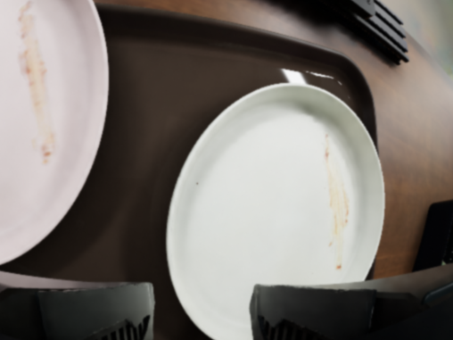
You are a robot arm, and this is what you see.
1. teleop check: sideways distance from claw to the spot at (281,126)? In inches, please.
Roughly 2in right for the spot at (281,126).
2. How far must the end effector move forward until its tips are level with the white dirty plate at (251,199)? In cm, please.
Close to 8cm.
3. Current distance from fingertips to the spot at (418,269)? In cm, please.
Around 33cm, I'd say.
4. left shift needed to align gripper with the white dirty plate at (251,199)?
no
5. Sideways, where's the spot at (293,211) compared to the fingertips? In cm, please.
7cm right or so.
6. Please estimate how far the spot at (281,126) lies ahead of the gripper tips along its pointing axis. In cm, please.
9cm in the pointing direction.
